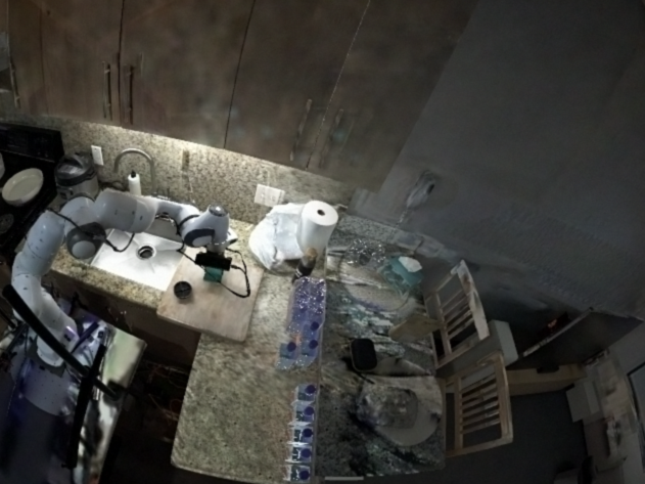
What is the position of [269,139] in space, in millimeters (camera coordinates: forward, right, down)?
(853, -163, -315)

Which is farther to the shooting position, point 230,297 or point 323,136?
point 230,297

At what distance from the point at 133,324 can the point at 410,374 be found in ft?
4.416

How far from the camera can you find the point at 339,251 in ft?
4.670

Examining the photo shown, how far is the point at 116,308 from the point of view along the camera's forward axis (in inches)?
44.68

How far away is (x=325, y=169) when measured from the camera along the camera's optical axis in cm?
92.3

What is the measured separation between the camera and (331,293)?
1.237 m

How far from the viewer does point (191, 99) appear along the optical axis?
0.751 meters

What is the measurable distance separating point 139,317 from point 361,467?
114.5cm

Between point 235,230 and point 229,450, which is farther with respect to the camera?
point 235,230

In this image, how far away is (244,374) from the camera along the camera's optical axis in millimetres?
995

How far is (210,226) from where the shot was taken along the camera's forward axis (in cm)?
92.6

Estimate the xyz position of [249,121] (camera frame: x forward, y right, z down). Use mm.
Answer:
(808, -218, -362)

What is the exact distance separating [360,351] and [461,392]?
2.596 ft

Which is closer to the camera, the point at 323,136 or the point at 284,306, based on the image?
the point at 323,136

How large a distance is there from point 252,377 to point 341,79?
104.1 centimetres

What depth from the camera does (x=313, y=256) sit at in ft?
3.901

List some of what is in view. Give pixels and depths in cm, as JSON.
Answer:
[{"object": "cabinet door", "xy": [81, 64], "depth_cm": 61.1}, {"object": "chair", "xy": [471, 291], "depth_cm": 146.0}]
